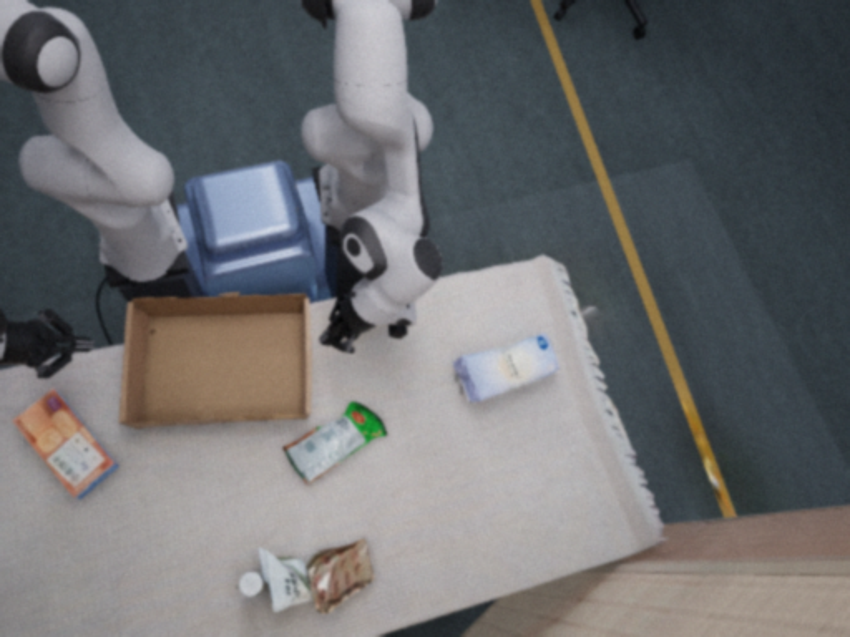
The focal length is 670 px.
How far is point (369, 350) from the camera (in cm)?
152.0
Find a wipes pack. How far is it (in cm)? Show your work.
Position in the image: (530, 355)
Opposite edges: (461, 382), (552, 349)
Size in pixels = sqrt((552 - 461)^2 + (382 - 349)^2) = 97 px
Actual size ≈ 21.5 cm
Distance = focal length * actual size / size in pixels = 670 * 21.5 / 97 = 148.5 cm
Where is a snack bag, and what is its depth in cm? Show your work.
Position in the image: (327, 448)
Opposite edges: (292, 466), (375, 414)
Size in pixels = sqrt((375 - 292)^2 + (466 - 414)^2) = 98 px
Actual size ≈ 20.7 cm
Distance = focal length * actual size / size in pixels = 670 * 20.7 / 98 = 141.5 cm
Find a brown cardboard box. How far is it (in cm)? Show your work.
Position in the image: (163, 357)
Opposite edges: (123, 364), (311, 353)
Size in pixels = sqrt((311 - 123)^2 + (364 - 353)^2) = 188 px
Actual size ≈ 37.3 cm
Distance = focal length * actual size / size in pixels = 670 * 37.3 / 188 = 132.9 cm
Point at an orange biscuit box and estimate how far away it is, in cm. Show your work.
Position in the image: (78, 450)
Opposite edges: (33, 403), (98, 484)
Size in pixels = sqrt((98 - 33)^2 + (484 - 403)^2) = 104 px
Actual size ≈ 21.0 cm
Distance = focal length * actual size / size in pixels = 670 * 21.0 / 104 = 135.3 cm
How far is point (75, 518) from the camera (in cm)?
131.5
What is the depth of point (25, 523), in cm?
129.9
